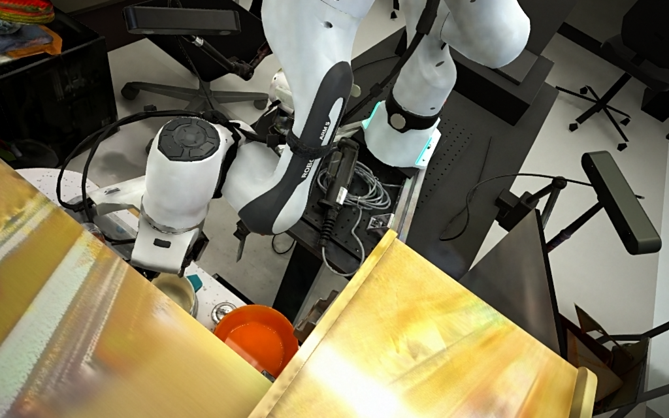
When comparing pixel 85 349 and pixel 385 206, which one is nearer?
pixel 85 349

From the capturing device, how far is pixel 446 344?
464 mm

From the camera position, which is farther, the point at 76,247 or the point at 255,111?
the point at 255,111

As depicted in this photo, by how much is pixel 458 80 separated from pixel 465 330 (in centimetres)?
104.0

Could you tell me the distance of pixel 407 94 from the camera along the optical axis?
861 millimetres

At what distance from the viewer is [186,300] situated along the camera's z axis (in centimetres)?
84.3

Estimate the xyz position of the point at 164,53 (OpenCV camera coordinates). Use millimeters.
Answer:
(-866, -792, 2186)

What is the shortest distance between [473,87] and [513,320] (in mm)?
899

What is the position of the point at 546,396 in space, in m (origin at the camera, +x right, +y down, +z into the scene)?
(0.228, 0.202, 0.460)

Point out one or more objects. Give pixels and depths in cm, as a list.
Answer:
- enabling switch (336, 166): 91.1 cm

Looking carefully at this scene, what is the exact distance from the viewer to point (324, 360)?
1.363ft

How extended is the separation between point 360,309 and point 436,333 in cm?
8.9

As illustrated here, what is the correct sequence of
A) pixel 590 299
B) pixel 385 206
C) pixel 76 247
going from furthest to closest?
pixel 590 299 → pixel 385 206 → pixel 76 247

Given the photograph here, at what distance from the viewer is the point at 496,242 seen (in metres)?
2.021

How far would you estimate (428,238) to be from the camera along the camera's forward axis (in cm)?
94.4

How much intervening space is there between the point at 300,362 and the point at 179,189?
0.833 ft

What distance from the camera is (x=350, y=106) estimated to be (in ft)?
3.814

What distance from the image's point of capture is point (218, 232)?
1639mm
